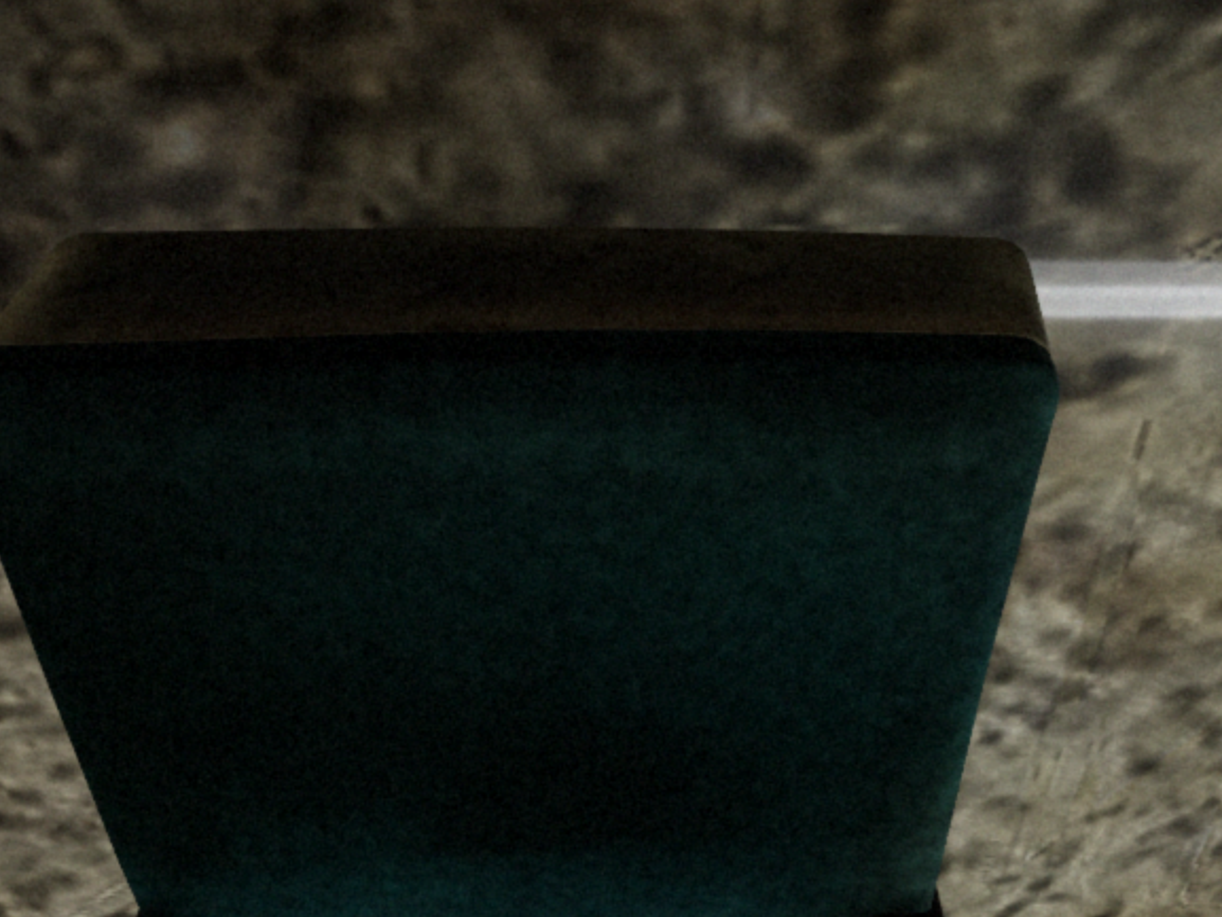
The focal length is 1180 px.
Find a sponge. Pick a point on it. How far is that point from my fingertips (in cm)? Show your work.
Where the fingertips would meet: pixel (551, 851), depth ≈ 12.5 cm
Sponge: pixel (306, 500), depth ≈ 7.7 cm
Ahead = object depth - fingertip depth = 7.7 - 12.5 = -4.8 cm
Right of the fingertips ≈ -1.4 cm
Down from the fingertips ≈ -3.8 cm
Distance = √(ahead² + right² + down²) = √((-4.8)² + (-1.4)² + (-3.8)²) = 6.3 cm
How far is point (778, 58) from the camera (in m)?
0.129
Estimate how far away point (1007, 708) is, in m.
0.189
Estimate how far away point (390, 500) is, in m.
0.077
